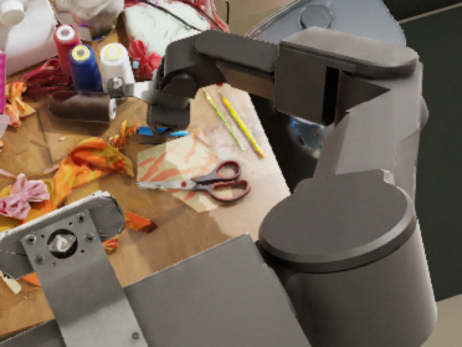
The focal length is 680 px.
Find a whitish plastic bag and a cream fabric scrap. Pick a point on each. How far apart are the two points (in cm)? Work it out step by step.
Whitish plastic bag: pixel (91, 11), depth ≈ 122.8 cm
Cream fabric scrap: pixel (169, 154), depth ≈ 118.2 cm
Offset across the image ≈ 29.4 cm
Depth offset = 122.8 - 118.2 = 4.6 cm
Straight-line distance = √(offset across the image² + depth offset²) = √(29.4² + 4.6²) = 29.8 cm
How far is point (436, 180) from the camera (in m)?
1.915
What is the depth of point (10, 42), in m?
1.216
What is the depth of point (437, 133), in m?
1.973
